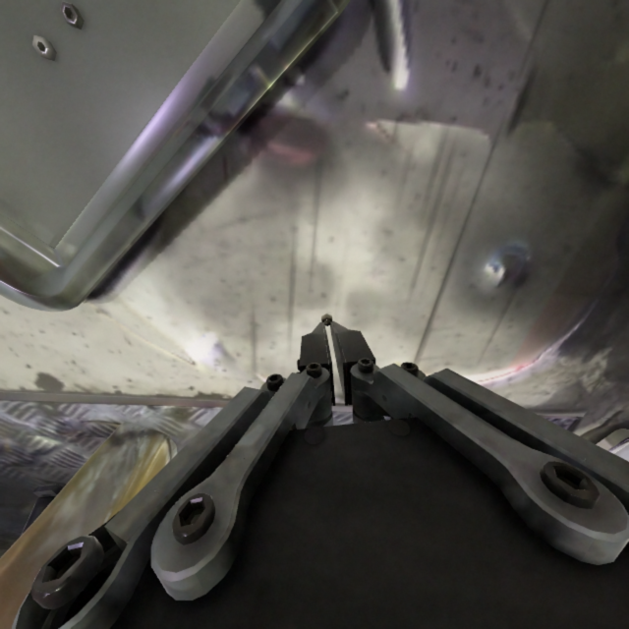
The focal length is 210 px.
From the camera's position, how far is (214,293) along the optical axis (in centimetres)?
19.0

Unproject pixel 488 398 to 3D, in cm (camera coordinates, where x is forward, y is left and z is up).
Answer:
(4.5, -3.8, -1.8)

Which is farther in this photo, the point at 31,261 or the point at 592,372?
the point at 592,372

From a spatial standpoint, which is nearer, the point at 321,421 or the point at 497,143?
the point at 321,421

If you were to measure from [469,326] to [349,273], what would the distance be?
138 millimetres

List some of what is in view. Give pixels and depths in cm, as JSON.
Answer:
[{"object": "tiny nut", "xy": [66, 10], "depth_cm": 11.3}]

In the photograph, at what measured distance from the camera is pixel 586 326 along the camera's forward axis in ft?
0.72

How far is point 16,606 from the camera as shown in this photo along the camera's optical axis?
13.7 cm

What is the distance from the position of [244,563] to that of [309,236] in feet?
0.57

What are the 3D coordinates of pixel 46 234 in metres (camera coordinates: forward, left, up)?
(0.161, 0.205, 0.061)

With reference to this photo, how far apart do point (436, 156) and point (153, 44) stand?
188mm

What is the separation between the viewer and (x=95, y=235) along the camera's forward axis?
157 mm

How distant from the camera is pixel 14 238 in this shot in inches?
6.36

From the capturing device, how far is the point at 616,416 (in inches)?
11.07

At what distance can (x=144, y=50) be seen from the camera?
12.2cm

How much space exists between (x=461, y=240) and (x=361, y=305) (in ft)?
0.32

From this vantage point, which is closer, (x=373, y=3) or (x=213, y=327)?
(x=373, y=3)

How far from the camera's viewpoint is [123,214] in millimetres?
139
